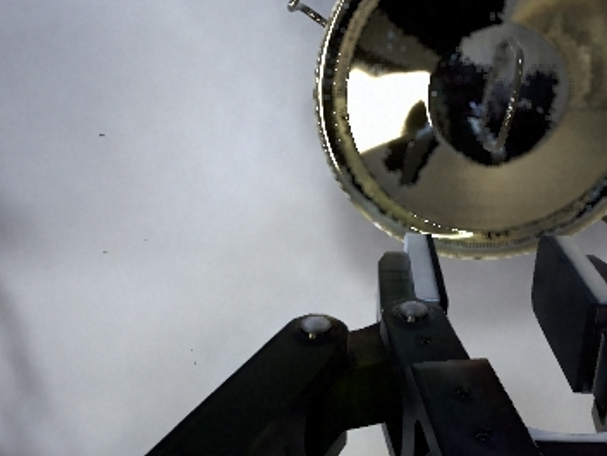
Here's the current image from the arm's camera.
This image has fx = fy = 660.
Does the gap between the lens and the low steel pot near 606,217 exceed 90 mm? yep
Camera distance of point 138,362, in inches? about 10.8 in
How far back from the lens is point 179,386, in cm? about 27.9 cm
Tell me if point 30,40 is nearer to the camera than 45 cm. yep
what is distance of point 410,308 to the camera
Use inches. about 4.7 in
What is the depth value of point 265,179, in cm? about 23.5 cm
